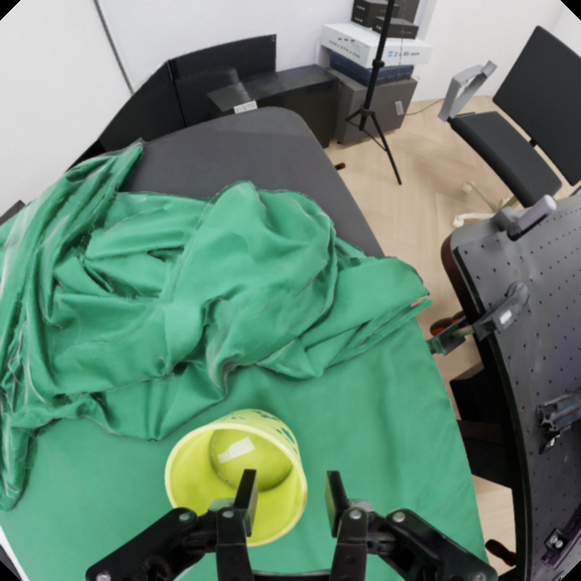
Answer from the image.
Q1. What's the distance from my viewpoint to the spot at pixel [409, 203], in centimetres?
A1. The spot at pixel [409, 203] is at a depth of 119.5 centimetres.

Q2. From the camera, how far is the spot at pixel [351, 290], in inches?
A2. From the viewpoint of this photo, the spot at pixel [351, 290] is 9.1 inches away.

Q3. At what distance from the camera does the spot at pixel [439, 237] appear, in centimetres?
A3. The spot at pixel [439, 237] lies at roughly 113.9 centimetres from the camera.

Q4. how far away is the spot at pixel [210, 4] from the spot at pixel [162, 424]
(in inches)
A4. The Euclidean distance from the spot at pixel [162, 424] to the spot at pixel [210, 4] measures 48.6 inches.

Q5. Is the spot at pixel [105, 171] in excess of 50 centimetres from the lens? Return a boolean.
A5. false

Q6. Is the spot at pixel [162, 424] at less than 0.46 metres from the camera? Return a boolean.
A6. true

